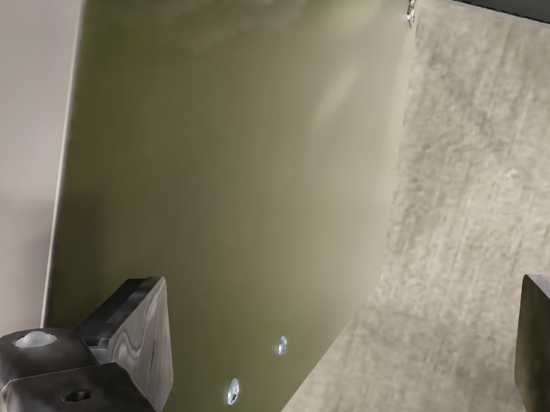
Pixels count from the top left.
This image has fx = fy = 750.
left or right of the gripper, the spot at (141, 200)? Use a full sentence. Answer: The lateral correction needed for the spot at (141, 200) is to the left.
Which way, and how far, should the hand shift sideways to be centered on the spot at (368, 0)? Use a full sentence. Answer: Lining my fingers up with the spot at (368, 0) takes a sideways move of 0.02 m to the right.
Distance, please: fingertips to the spot at (266, 207). Use a full sentence. Answer: Right now, the spot at (266, 207) is 0.13 m from the gripper tips.
